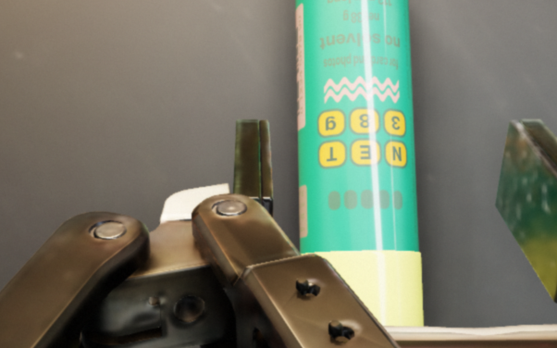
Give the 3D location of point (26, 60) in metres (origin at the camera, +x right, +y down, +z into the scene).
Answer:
(-0.070, -0.032, 0.215)

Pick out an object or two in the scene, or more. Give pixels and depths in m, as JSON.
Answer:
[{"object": "glue stick", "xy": [341, 85], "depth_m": 0.188}]

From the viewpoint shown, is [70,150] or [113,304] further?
[70,150]

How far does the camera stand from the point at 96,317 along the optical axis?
0.381ft

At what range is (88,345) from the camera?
12.0 centimetres

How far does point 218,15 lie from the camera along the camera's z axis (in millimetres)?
220

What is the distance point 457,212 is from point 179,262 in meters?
0.12

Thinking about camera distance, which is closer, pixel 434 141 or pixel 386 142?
pixel 386 142

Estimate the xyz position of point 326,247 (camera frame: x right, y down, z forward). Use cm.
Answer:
(1.1, 1.7, 18.4)

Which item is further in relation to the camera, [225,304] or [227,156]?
[227,156]

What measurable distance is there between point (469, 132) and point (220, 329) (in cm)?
11.8

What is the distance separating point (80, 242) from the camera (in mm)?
112

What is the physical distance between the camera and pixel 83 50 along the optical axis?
21.6cm

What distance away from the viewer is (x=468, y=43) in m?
0.22

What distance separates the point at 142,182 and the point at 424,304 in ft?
0.27

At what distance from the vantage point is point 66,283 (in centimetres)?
10.3

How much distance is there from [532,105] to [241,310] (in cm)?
14.5

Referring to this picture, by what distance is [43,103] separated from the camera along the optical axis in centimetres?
21.4
